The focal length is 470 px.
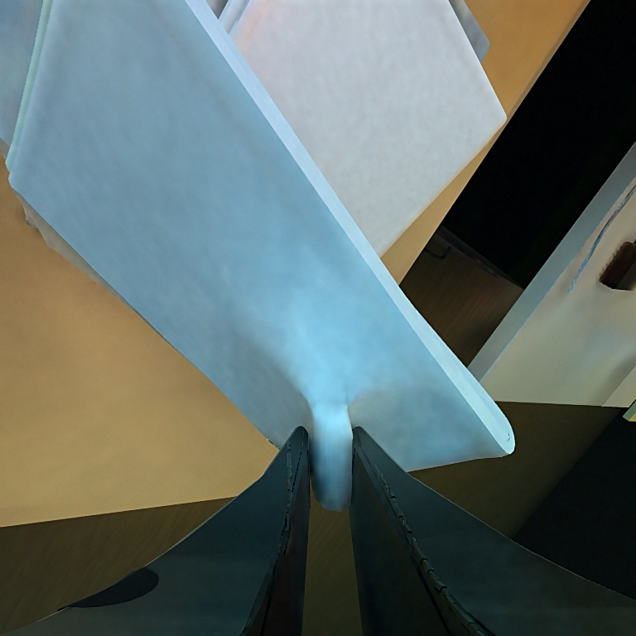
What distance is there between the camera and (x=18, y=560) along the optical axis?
1381 millimetres

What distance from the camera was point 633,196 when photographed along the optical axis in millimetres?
646

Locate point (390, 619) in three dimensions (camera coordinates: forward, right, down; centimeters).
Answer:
(6.2, 1.0, 4.0)

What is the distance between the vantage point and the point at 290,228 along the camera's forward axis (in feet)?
0.309

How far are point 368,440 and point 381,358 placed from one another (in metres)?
0.017

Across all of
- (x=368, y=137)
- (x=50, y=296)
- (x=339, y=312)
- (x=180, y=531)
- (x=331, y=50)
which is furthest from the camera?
(x=180, y=531)

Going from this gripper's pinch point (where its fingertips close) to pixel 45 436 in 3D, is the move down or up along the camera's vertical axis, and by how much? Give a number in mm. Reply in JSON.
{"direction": "down", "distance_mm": 50}

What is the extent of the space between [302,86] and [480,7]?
21.0 cm

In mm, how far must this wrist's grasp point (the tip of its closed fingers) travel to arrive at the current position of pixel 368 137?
148

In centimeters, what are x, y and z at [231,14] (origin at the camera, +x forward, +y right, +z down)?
(16.4, -3.0, -10.6)

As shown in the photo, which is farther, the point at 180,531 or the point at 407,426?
the point at 180,531

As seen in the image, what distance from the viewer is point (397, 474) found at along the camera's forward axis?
76 mm

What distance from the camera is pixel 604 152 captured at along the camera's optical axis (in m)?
0.831

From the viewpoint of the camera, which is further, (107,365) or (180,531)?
(180,531)

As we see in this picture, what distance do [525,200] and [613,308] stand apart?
327mm

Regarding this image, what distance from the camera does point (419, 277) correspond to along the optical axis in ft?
6.062

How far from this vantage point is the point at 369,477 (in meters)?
0.076

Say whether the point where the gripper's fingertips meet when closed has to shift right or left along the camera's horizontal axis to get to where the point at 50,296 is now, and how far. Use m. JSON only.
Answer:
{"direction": "left", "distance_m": 0.144}

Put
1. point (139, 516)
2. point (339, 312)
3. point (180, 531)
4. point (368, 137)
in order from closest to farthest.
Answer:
point (339, 312) < point (368, 137) < point (139, 516) < point (180, 531)

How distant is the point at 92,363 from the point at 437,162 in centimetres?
23.1

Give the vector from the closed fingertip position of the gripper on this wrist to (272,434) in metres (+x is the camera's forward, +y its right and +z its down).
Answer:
(0.027, -0.016, 0.010)

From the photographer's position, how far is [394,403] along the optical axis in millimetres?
107

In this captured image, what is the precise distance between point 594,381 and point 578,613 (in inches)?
52.69

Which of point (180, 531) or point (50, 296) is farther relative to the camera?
point (180, 531)

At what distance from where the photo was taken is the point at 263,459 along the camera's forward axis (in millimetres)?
464

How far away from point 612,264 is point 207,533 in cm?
83.5

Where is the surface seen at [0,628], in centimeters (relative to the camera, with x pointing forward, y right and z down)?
(149.7, -101.7, 99.3)
